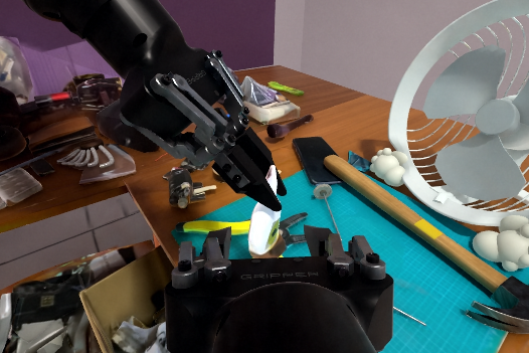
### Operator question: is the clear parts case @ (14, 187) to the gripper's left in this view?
Yep.

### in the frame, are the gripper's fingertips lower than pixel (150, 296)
Nope.

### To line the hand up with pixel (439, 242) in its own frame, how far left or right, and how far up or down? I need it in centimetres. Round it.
Right: 20 cm and down: 4 cm.

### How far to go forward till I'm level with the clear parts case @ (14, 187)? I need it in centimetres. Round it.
Roughly 21 cm.

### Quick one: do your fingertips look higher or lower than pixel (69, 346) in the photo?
Higher.

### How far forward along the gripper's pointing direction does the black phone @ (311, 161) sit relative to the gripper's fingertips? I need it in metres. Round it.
Roughly 0.25 m.

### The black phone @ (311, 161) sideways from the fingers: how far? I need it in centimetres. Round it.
Right: 9 cm.

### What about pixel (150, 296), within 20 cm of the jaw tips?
Nope.

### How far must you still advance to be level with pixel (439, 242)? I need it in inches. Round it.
Roughly 3 in.

